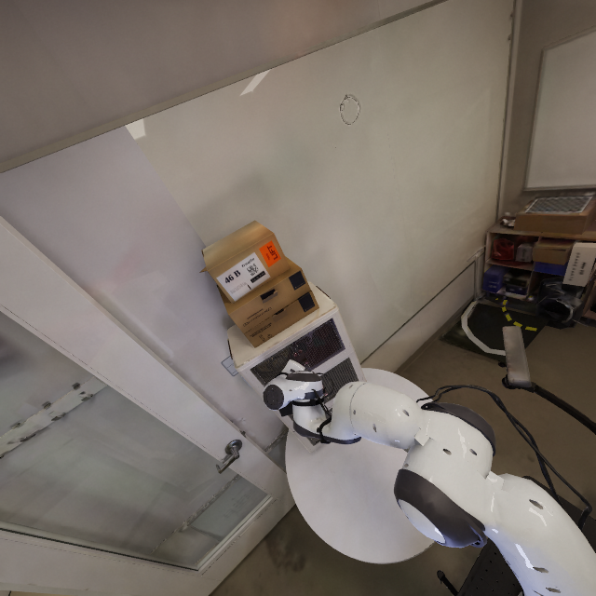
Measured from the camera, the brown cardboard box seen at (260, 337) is 91.8 centimeters away.
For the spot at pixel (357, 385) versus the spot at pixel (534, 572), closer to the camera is the spot at pixel (534, 572).
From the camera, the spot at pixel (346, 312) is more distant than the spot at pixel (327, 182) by 38.9 centimeters.
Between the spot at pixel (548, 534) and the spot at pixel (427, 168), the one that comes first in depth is the spot at pixel (548, 534).
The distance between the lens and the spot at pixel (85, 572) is 103.2 centimeters.
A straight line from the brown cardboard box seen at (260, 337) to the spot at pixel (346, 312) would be 80.9 centimeters long.
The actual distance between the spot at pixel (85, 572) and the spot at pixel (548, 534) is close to 173.4 centimeters.
